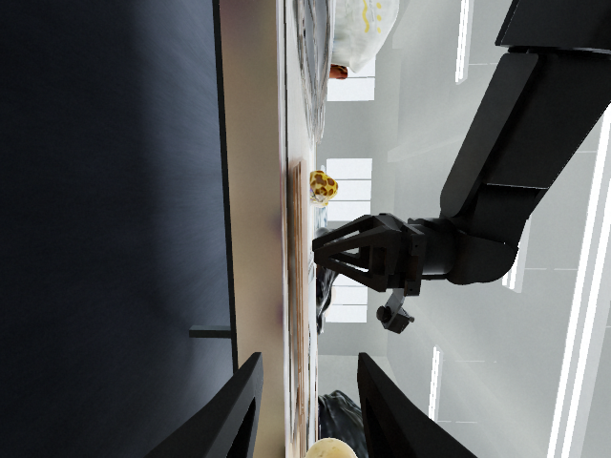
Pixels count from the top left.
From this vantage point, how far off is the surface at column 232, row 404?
6.6 centimeters
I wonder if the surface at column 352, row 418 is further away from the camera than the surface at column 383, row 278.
Yes
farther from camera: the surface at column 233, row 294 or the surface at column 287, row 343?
The surface at column 233, row 294
